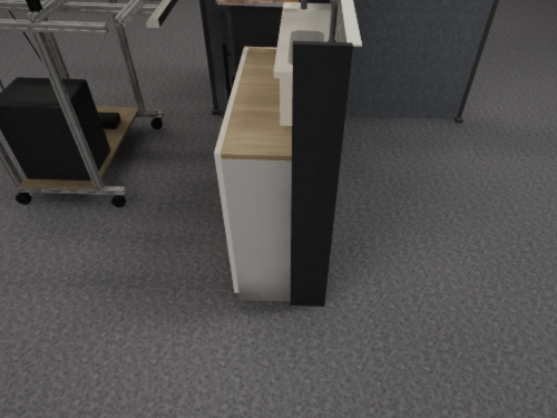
How much is the distance from the white cabinet near [243, 58] to pixel [502, 231]? Use a full sentence. The straight-line distance between the white cabinet near [243, 58] and pixel [502, 231] is 3.1 ft.
Can you estimate how far pixel [431, 326] is from pixel [32, 124]? Use a full sentence. The distance from pixel [32, 124] to pixel [431, 326] is 3.9 ft.
what depth is pixel [89, 106] at
Use a full sentence. The camera is separated from pixel [89, 106] by 4.2 ft.
